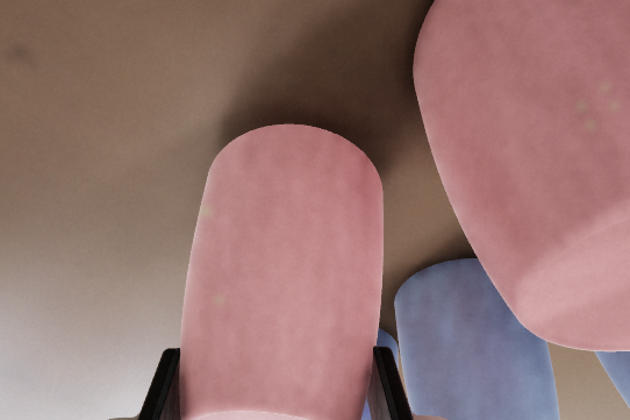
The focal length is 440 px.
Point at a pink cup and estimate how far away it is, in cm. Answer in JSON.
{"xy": [302, 260], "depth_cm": 13.1}
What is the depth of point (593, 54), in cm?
8.6
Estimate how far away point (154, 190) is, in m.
0.22
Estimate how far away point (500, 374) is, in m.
0.20
